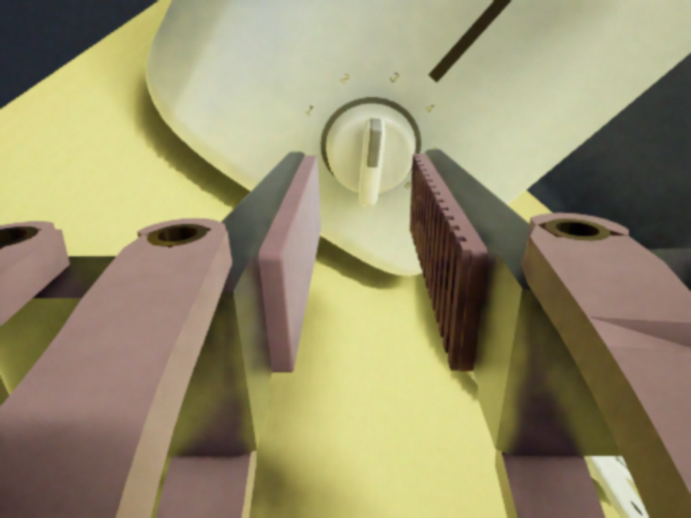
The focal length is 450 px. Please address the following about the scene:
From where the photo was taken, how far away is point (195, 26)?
119 millimetres

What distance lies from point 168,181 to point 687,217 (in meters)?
0.696

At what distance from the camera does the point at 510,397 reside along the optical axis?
0.049m

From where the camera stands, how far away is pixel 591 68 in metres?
0.116

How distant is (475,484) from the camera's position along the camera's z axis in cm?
14.3

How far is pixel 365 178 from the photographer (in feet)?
0.395

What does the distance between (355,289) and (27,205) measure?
0.103 m

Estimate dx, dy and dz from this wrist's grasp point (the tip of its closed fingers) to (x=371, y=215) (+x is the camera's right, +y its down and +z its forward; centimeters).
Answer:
(0.4, 0.1, 3.7)

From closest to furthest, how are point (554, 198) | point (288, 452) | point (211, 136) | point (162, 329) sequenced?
point (162, 329) → point (288, 452) → point (211, 136) → point (554, 198)

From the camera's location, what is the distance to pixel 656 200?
1.926 ft

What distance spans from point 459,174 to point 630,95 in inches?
3.10

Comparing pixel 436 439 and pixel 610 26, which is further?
pixel 436 439

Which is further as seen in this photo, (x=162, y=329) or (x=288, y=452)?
(x=288, y=452)

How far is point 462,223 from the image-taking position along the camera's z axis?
0.210ft

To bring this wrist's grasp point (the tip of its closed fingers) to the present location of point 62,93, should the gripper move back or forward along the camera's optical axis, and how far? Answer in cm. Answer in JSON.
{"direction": "forward", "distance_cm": 2.2}

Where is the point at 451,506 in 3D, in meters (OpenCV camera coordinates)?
(0.031, 0.072, 0.130)

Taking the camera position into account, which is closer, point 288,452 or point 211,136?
point 288,452

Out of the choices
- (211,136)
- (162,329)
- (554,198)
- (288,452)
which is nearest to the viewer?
(162,329)

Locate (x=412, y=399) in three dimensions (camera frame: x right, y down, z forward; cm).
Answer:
(2.2, 4.7, 14.8)

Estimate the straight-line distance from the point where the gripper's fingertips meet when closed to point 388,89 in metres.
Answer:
0.032

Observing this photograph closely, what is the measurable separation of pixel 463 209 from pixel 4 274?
0.057 m

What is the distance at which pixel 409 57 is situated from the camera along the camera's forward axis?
0.114 metres

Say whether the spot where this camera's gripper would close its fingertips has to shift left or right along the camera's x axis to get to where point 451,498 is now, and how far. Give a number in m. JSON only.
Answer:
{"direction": "right", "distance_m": 0.026}

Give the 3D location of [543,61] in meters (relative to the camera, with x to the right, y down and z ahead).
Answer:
(0.051, -0.051, 0.114)

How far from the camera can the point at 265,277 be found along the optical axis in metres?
0.057

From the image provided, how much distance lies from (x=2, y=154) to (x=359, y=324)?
0.361 feet

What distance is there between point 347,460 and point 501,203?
8.0 cm
